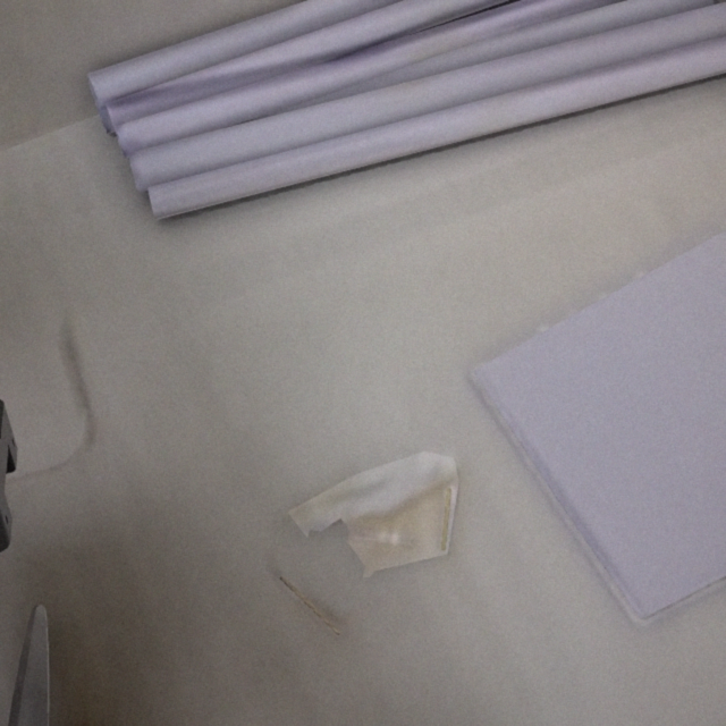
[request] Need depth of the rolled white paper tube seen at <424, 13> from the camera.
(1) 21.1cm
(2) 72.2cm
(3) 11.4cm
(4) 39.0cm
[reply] 2
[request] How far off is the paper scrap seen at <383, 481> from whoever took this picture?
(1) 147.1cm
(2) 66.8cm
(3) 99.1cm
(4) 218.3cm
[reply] 2
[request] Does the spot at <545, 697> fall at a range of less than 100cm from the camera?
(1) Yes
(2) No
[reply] 1
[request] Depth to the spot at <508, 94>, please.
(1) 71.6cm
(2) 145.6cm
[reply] 1
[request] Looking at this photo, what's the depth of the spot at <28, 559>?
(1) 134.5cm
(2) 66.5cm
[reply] 2
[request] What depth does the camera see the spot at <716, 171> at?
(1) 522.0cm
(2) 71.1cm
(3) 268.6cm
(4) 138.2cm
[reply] 2
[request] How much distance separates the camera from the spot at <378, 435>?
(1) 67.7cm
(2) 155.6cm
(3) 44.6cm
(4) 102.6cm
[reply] 1
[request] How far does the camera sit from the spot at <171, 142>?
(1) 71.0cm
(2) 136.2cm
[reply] 1
